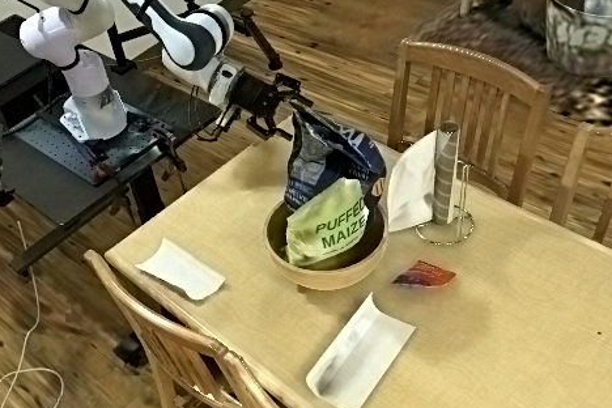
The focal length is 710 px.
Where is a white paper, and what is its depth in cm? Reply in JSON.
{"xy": [355, 369], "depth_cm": 145.7}
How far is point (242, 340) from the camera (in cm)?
155.7
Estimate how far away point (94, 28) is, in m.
1.85
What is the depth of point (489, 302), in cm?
151.6
